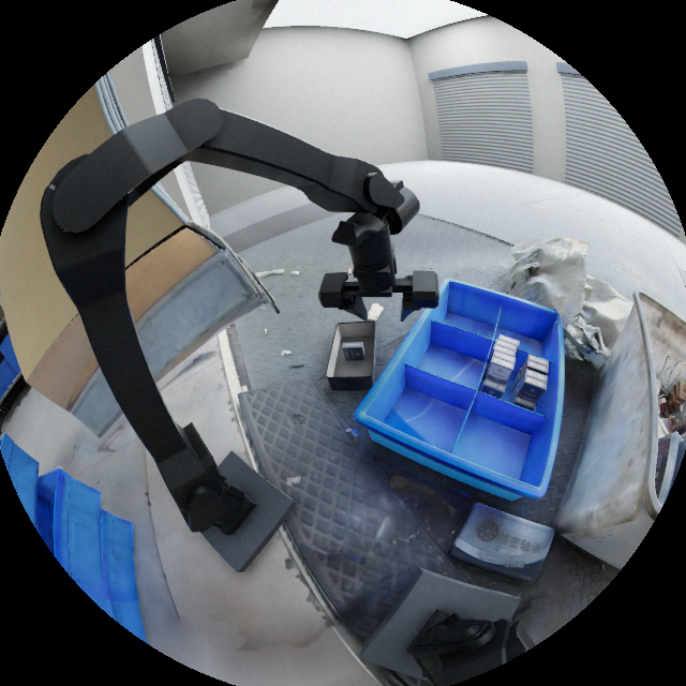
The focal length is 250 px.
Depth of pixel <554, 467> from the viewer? about 29.0 centimetres
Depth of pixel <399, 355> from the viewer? about 43.1 centimetres
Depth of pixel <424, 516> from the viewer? about 30.8 centimetres
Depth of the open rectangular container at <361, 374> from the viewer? about 54.1 centimetres
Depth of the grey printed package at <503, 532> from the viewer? about 24.3 centimetres
